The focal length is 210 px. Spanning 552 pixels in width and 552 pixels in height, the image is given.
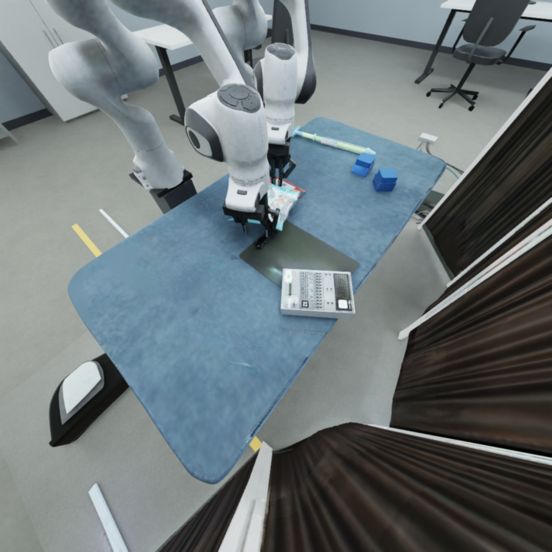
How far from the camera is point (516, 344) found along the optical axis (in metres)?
0.439

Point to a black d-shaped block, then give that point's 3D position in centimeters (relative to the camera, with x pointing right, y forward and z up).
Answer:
(83,415), at (-90.9, 96.7, -66.0)

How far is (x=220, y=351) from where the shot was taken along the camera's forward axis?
20.29 inches

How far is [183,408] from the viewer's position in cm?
45.6

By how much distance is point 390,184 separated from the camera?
78.0 cm

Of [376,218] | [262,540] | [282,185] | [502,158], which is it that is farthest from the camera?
[502,158]

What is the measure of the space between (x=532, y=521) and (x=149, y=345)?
2.111ft

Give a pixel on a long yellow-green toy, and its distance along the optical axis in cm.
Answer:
(343,145), 93.9 cm

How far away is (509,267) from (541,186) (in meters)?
0.651

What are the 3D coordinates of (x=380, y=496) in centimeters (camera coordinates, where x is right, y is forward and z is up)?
(15.0, 29.3, -31.5)

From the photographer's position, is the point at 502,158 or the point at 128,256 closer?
the point at 128,256

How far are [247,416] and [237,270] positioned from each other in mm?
379

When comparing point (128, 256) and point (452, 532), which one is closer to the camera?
point (452, 532)

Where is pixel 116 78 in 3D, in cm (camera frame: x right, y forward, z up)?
(-43.3, 55.5, 53.5)

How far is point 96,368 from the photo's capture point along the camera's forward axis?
40.50 inches

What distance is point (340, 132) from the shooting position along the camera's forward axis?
1.038 metres

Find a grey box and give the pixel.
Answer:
(337, 303)

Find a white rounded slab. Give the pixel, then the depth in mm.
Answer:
[71,398], 950 mm

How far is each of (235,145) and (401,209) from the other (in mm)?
665

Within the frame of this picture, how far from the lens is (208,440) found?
0.427m

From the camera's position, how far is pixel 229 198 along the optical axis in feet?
1.416
